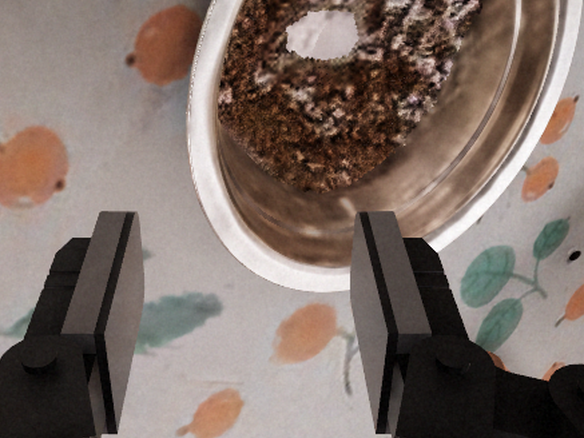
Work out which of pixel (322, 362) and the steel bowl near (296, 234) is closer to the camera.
That would be the steel bowl near (296, 234).

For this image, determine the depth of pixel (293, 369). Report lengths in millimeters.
It's roughly 326 millimeters from the lens.

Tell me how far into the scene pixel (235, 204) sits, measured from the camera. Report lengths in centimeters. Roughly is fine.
Around 21 centimeters.

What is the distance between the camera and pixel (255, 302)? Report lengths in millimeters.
About 297 millimeters from the camera.

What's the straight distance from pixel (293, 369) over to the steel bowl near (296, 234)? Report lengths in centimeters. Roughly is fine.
Around 10 centimeters.

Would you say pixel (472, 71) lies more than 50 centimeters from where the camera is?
No

